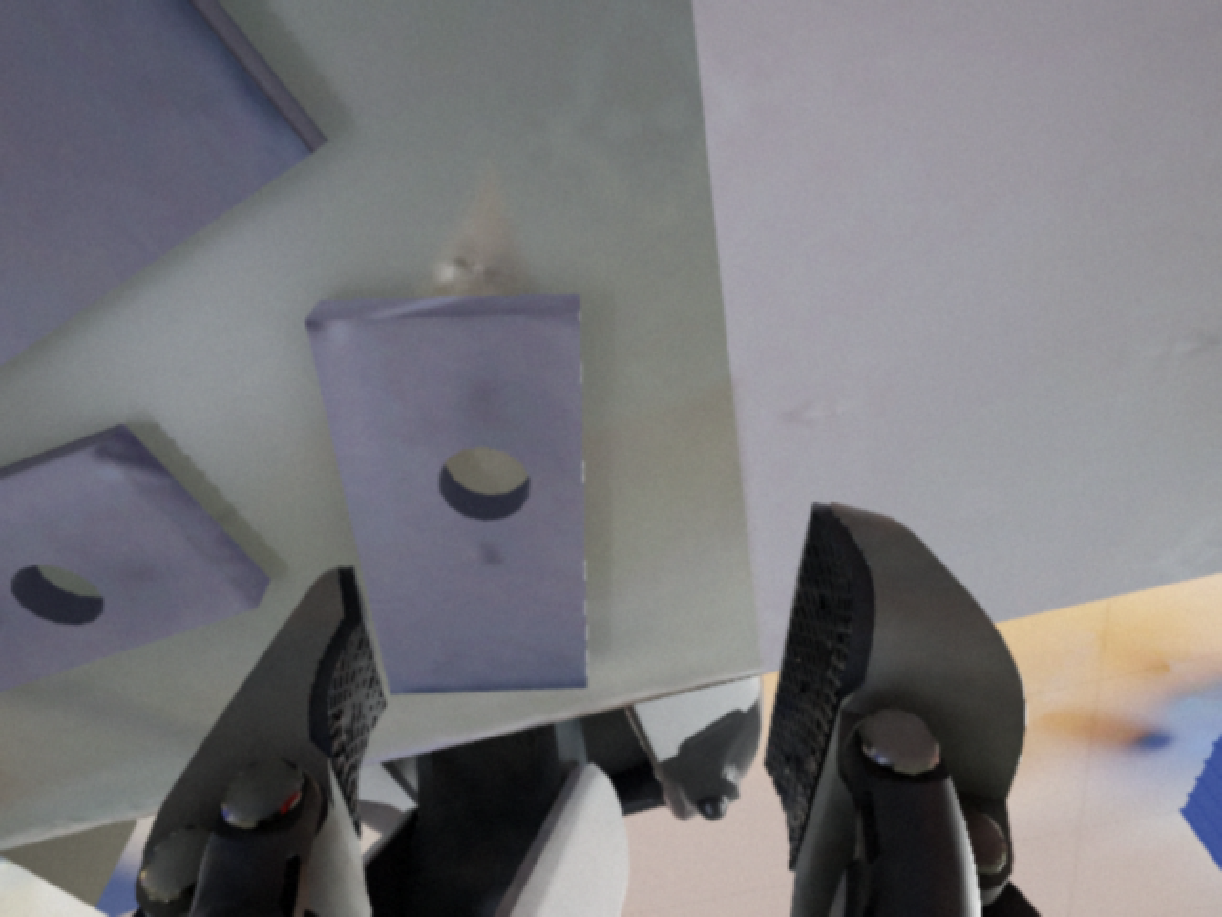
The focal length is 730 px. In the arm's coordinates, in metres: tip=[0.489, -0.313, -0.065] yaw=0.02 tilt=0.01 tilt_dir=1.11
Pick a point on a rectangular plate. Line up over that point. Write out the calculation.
Rectangular plate: pixel (430, 375)
Where the gripper would land: (579, 485)
Offset right in the image ≈ -0.026 m
Offset up in the image ≈ 0.027 m
Image right, in the arm's axes = (cos(yaw), sin(yaw)) = (cos(0.02), sin(0.02)) = (1.000, 0.020)
Image up, in the arm's axes = (-sin(yaw), cos(yaw)) = (-0.020, 1.000)
Move = offset right × image right + offset up × image up = -0.026 × (1.000, 0.020) + 0.027 × (-0.020, 1.000) = (-0.027, 0.026) m
New position = tip + move = (0.489, -0.313) + (-0.027, 0.026) = (0.462, -0.287) m
Distance to move = √((-0.027)² + 0.026²) = 0.037 m
Lined up already (within 0.02 m)? 0.037 ≥ 0.02, so no
